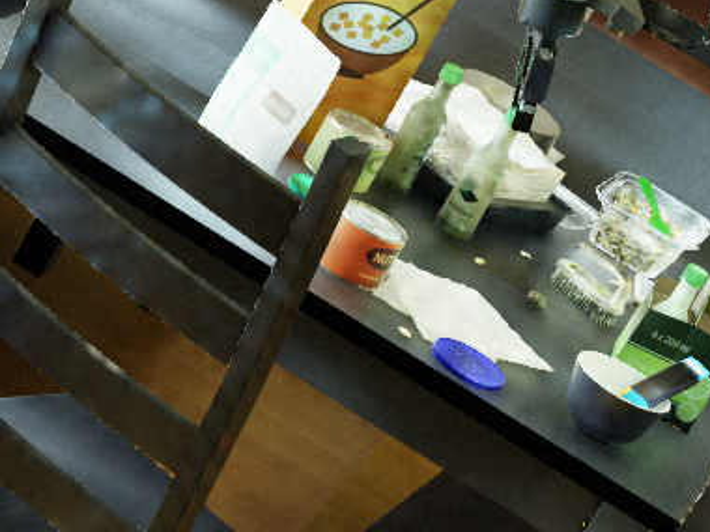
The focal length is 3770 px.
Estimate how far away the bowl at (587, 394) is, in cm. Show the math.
Real span ≈ 10.4 cm
Opposite edges: (575, 366), (643, 434)
Span in the image = √((643 - 575)² + (434 - 366)²) = 96 px
Distance from the camera = focal length × real span / span in the image = 3770 × 10.4 / 96 = 408.4 cm
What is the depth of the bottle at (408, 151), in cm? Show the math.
Real span ≈ 14.7 cm
Opposite edges: (387, 190), (446, 81)
Span in the image = √((446 - 387)² + (190 - 81)²) = 124 px
Distance from the camera = focal length × real span / span in the image = 3770 × 14.7 / 124 = 446.9 cm
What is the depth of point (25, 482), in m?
3.689
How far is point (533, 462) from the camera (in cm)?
402.0
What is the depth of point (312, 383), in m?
4.057
